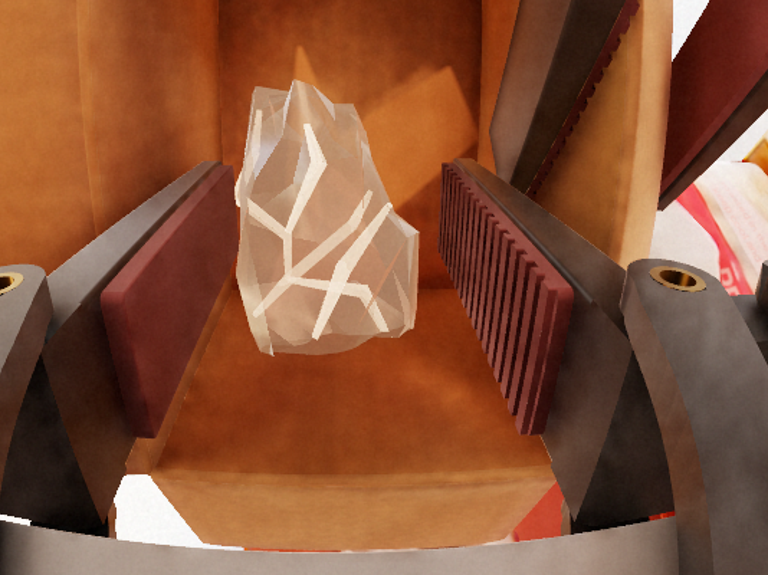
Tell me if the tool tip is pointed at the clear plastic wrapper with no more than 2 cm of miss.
Yes.
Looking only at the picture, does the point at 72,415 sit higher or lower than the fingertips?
Lower.
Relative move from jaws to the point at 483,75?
Right by 4.6 cm / up by 3.0 cm / forward by 5.0 cm.
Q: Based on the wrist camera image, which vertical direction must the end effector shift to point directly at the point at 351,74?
Up.
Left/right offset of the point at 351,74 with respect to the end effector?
Right by 0.4 cm.
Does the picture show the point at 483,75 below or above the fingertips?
Above.
